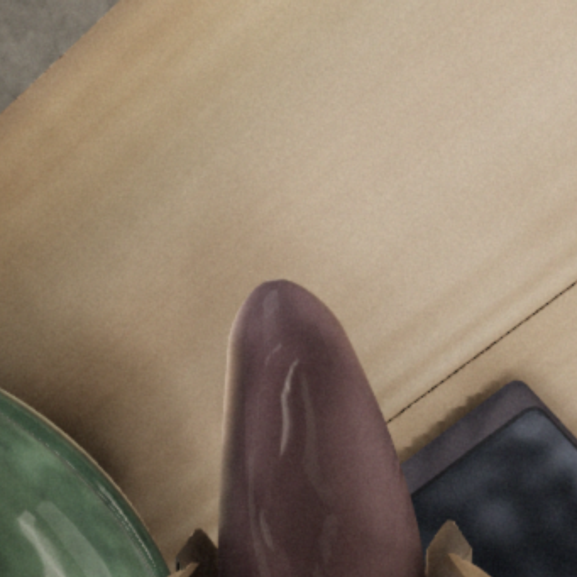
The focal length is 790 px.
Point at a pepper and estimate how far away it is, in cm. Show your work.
Location: (340, 555)
Edge pixels: (220, 464), (401, 464)
Size in the image = 401 - 220 = 181 px
Actual size ~ 3.2 cm
Depth = focal length * actual size / size in the image = 790 * 3.2 / 181 = 14.0 cm
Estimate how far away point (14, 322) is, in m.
0.242
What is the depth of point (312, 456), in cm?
12.8
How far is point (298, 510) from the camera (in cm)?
12.8
